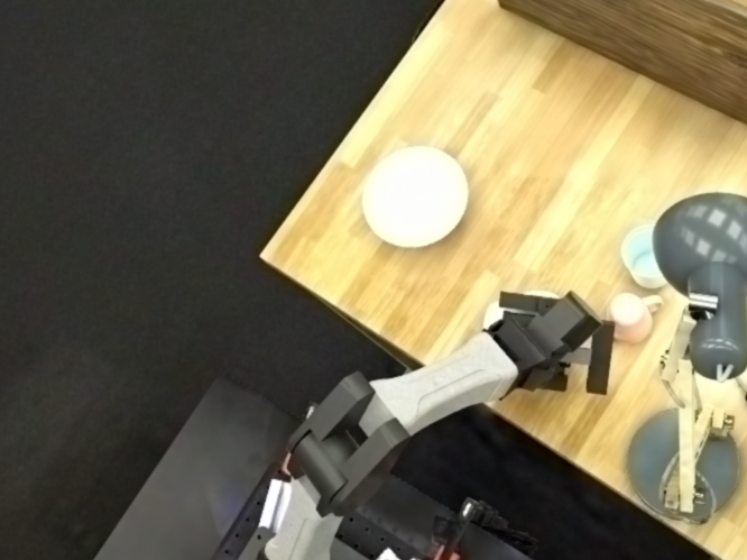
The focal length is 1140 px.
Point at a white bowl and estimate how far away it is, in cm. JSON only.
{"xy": [432, 180], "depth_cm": 171.2}
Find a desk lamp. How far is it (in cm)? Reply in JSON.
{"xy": [706, 245], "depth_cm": 115.2}
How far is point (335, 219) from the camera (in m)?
1.734
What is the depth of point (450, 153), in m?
1.732
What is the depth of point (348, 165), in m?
1.761
